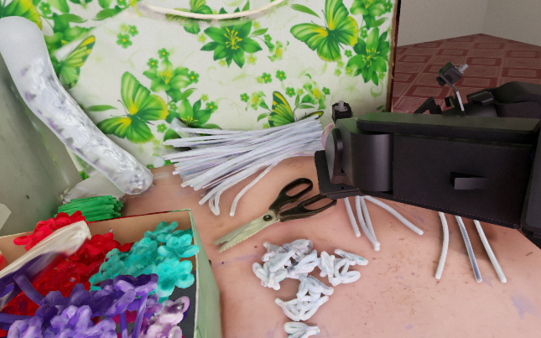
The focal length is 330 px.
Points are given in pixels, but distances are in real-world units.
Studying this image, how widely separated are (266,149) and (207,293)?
1.196ft

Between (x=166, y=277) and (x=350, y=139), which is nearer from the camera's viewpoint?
(x=166, y=277)

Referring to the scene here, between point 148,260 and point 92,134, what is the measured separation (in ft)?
1.211

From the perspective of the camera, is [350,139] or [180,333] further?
[350,139]

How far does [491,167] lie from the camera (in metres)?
0.233

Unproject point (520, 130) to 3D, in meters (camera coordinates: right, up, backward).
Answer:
(0.176, 0.027, -0.221)

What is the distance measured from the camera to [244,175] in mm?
632

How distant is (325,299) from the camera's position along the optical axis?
0.390 m

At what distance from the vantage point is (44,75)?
1.732 ft

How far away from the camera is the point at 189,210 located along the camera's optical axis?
353mm

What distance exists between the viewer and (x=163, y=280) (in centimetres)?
27.3

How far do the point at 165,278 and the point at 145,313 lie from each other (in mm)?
32

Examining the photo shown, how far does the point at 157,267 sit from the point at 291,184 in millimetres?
346

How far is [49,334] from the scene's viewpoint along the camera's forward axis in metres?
0.196

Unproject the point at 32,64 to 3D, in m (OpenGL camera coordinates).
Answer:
(-0.354, 0.156, -0.509)

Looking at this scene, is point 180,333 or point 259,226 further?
point 259,226

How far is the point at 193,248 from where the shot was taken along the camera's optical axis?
292mm
